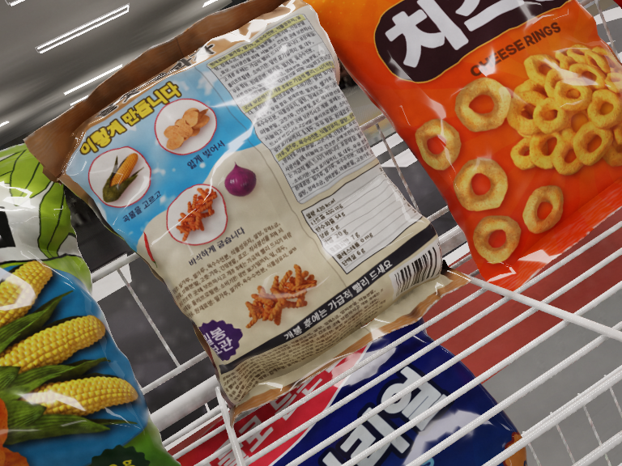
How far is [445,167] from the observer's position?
33.8cm

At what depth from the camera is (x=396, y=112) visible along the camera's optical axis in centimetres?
35.1

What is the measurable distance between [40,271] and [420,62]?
0.754ft

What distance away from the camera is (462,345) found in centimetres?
205.8

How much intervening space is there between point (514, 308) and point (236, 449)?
1.956 meters

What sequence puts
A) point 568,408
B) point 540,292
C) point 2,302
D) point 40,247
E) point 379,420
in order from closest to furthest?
point 568,408, point 2,302, point 40,247, point 379,420, point 540,292

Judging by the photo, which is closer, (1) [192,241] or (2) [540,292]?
(1) [192,241]

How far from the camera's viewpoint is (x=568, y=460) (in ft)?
4.600

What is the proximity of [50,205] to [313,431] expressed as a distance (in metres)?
0.197

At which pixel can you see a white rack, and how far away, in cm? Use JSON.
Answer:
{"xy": [161, 416], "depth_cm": 37.9}

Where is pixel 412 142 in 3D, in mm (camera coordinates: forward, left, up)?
(352, -58, 52)

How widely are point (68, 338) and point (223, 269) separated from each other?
0.080 metres

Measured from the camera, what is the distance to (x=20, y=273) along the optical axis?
0.300 m

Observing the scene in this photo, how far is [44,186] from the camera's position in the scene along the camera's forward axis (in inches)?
13.14

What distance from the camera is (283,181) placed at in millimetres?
313

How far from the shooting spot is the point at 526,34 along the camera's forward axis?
0.336 meters

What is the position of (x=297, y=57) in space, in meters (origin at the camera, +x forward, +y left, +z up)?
(0.329, 0.007, 0.094)

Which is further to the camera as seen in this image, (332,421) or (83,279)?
(332,421)
